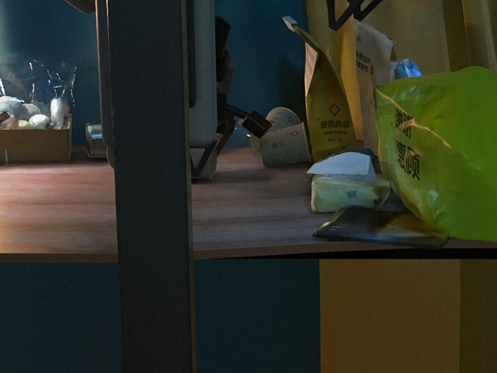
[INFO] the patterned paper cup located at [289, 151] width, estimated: 0.08 m
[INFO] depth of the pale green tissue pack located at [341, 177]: 2.88 m
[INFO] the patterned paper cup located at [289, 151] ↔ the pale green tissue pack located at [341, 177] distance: 0.23 m
